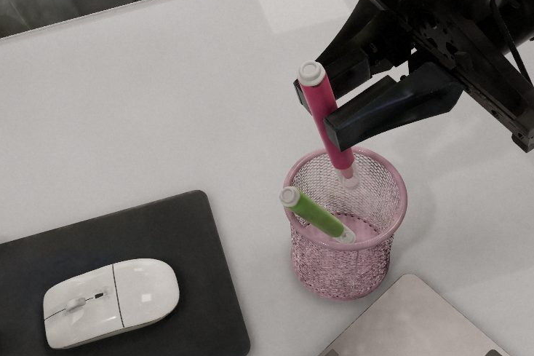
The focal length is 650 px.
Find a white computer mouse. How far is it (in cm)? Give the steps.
Position in the image: (152, 297)
Opposite edges: (44, 319), (177, 281)
Apparent size = sqrt((177 - 44)^2 + (319 - 281)^2) = 138 px
Real size: about 10.7 cm
Distance = focal length * real size / apparent size = 650 * 10.7 / 138 = 50.4 cm
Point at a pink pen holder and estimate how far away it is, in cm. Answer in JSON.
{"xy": [369, 247], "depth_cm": 43.7}
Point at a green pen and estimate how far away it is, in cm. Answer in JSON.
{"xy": [289, 198], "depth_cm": 43.4}
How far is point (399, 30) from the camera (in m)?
0.363
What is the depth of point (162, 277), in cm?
51.4
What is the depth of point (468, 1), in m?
0.325
